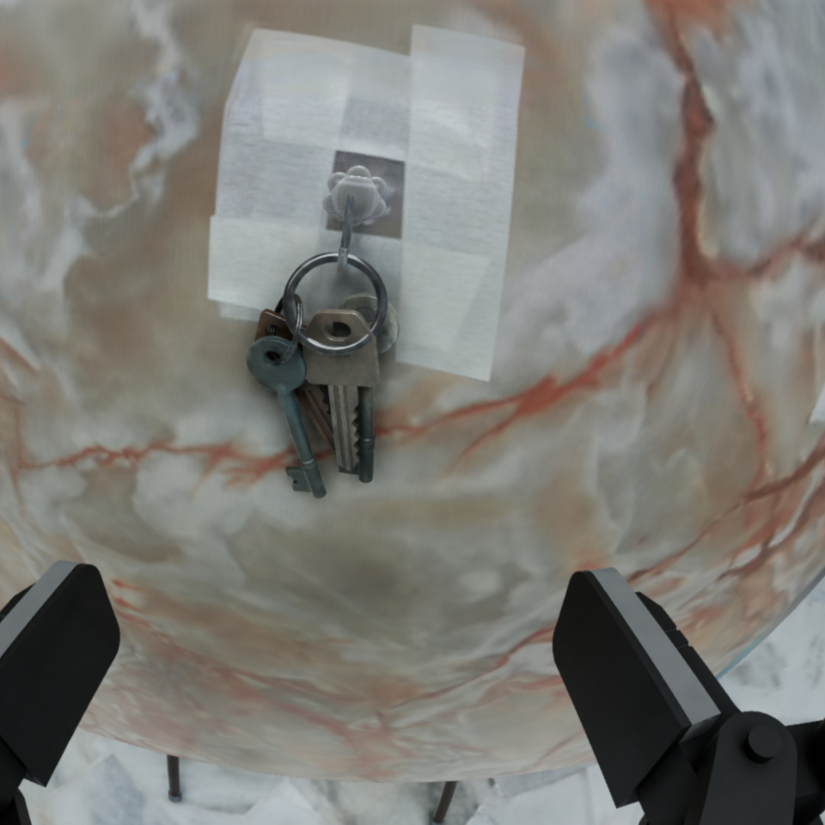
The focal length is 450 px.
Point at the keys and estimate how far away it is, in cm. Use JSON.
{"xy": [351, 386], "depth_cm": 14.6}
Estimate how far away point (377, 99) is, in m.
0.113
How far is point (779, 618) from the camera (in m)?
0.295
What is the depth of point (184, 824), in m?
0.535
